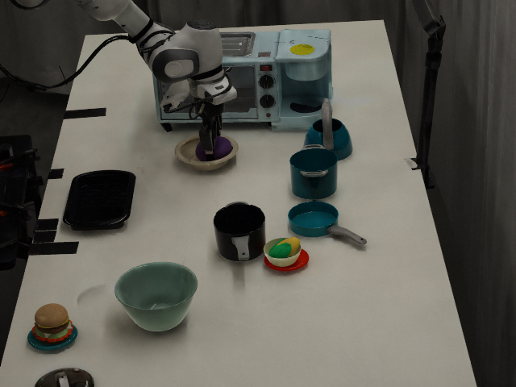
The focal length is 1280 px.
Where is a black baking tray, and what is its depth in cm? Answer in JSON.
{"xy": [95, 201], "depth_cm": 303.2}
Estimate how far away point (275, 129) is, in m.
3.295
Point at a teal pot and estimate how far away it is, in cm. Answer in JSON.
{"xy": [305, 181], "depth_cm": 296.6}
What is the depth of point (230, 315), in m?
2.617
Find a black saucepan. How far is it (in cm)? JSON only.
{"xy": [230, 227], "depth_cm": 285.0}
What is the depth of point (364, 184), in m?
3.046
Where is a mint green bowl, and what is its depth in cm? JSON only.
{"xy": [147, 301], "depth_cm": 264.3}
